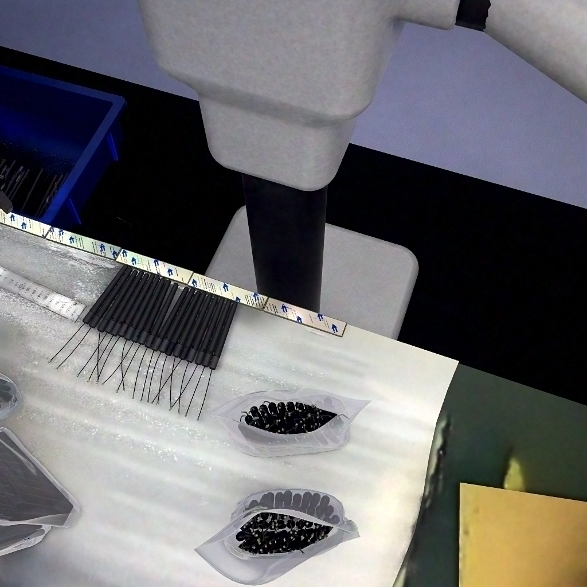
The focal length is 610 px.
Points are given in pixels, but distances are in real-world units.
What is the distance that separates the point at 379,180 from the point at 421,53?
584 millimetres

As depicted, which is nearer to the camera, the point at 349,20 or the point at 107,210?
the point at 349,20

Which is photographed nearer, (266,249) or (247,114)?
(247,114)

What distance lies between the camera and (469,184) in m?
1.88

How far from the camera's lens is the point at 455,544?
71.7 centimetres

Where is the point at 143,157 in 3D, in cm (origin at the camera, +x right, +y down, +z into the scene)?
(-47.4, -42.9, 194.0)

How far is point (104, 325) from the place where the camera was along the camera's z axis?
0.84 metres

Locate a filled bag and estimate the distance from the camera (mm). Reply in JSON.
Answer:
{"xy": [330, 416], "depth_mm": 669}

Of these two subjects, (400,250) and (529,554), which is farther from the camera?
(400,250)

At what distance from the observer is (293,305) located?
2.793 ft

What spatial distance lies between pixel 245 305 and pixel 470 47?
1.72m

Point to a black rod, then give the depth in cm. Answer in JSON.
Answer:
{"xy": [147, 328], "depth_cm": 83.3}

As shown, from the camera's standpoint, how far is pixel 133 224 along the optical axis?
4.799ft

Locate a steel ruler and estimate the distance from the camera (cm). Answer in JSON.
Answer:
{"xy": [18, 285], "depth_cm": 87.4}

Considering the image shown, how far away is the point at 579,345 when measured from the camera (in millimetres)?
1632

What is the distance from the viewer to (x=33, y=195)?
109.1 centimetres

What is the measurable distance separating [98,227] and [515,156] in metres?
1.30

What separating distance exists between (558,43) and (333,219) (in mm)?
1321

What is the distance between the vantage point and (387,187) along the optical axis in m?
1.88

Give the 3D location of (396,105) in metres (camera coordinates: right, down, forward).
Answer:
(0.341, -0.623, 2.034)
